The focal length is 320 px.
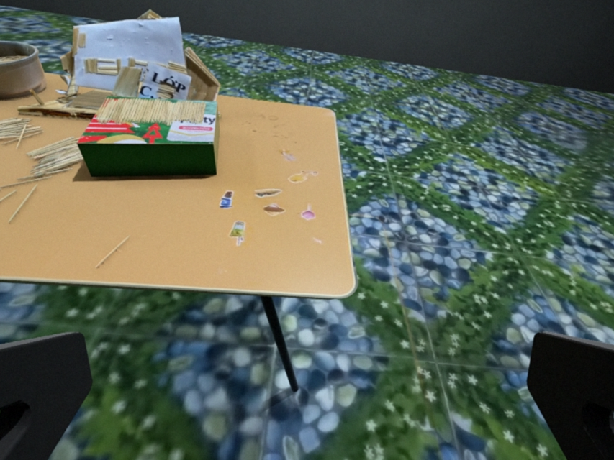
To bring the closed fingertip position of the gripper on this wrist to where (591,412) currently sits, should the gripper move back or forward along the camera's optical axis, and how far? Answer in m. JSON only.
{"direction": "back", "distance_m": 0.017}

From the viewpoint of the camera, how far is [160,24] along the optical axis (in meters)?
0.45

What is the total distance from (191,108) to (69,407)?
0.42 meters

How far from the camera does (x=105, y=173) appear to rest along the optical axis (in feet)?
1.20

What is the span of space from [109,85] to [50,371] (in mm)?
503

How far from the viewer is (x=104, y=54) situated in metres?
0.45

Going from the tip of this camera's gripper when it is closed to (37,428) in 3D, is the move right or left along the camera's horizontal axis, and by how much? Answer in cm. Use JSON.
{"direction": "left", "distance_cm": 5.0}

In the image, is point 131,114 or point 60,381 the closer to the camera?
point 60,381

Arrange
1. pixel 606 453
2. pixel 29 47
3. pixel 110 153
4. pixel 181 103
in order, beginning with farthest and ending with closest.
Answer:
pixel 29 47 > pixel 181 103 > pixel 110 153 > pixel 606 453

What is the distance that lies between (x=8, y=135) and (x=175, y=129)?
213mm

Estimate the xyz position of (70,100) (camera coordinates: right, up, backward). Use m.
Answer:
(-0.344, 0.190, -0.477)

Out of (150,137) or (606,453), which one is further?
(150,137)

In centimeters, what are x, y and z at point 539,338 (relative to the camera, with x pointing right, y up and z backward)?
(5.0, -2.3, -6.6)

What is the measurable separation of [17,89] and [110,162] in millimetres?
258

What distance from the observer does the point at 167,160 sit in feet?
1.20

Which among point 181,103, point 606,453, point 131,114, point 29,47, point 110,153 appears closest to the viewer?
point 606,453

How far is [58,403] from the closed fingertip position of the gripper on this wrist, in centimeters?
5.1

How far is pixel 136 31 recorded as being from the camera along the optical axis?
1.484 feet

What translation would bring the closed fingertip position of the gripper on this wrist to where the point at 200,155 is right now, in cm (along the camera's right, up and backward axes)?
(-12.3, 11.5, -29.9)

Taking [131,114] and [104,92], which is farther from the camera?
[104,92]

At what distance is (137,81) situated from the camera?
0.45 m

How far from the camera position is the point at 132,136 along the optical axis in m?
0.36

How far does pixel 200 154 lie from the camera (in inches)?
14.53

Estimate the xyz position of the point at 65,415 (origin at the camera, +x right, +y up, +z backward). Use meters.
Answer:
(-0.049, -0.038, -0.067)

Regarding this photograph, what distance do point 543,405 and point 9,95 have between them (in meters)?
0.66

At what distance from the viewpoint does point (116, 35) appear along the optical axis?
0.45 meters

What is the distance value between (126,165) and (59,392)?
0.35m
